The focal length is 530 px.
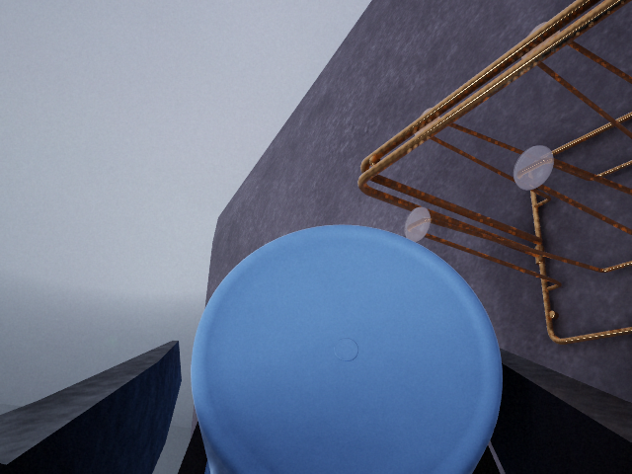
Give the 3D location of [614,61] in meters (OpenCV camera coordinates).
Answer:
(0.218, -0.128, 0.390)

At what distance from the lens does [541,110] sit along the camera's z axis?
440 mm

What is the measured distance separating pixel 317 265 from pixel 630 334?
296mm

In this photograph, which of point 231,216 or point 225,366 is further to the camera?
point 231,216

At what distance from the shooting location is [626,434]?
0.072 m

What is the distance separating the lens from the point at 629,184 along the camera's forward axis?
352 mm

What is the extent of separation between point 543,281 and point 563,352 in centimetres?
5.1

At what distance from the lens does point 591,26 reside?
197mm

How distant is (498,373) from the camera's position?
91 millimetres

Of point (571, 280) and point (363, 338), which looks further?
point (571, 280)

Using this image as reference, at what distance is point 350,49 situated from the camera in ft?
2.767

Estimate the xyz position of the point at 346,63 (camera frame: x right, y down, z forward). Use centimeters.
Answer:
(4.7, -27.2, 83.6)

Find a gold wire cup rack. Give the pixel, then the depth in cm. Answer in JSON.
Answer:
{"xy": [533, 162], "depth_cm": 23.6}

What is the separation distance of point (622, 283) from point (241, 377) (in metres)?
0.321

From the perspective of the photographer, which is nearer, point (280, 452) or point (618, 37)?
point (280, 452)

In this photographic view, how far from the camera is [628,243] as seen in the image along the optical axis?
341 millimetres

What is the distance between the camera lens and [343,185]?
0.726m

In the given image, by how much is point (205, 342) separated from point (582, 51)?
251mm
